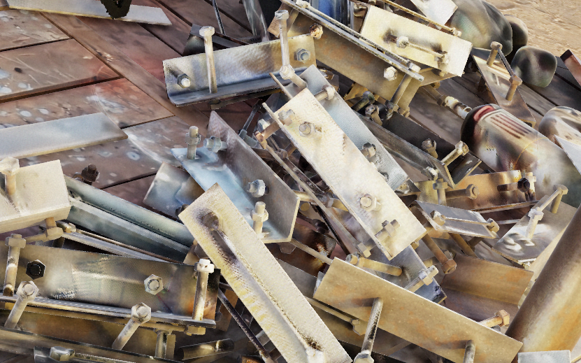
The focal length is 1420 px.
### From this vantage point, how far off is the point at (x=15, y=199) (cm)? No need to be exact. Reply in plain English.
The camera sees the point at (x=15, y=199) at a depth of 106 centimetres.

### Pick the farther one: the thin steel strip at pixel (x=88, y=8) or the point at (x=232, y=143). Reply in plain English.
Of the thin steel strip at pixel (x=88, y=8) and the point at (x=232, y=143), the more remote from the camera is the thin steel strip at pixel (x=88, y=8).

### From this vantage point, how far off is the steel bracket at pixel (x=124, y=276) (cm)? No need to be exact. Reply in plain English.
The camera's distance to the steel bracket at pixel (x=124, y=276) comes out to 107 centimetres.

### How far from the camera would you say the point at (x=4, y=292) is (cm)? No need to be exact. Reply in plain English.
From where the picture was taken, the point at (x=4, y=292) is about 104 centimetres away.

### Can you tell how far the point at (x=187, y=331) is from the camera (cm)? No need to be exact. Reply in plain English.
The camera's distance to the point at (x=187, y=331) comes out to 105 centimetres.

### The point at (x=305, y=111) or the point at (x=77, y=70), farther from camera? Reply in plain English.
Seen from the camera, of the point at (x=305, y=111) and the point at (x=77, y=70) the further one is the point at (x=77, y=70).

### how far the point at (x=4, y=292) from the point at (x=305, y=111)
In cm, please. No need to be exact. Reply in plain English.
The point at (x=4, y=292) and the point at (x=305, y=111) sit about 33 centimetres from each other.

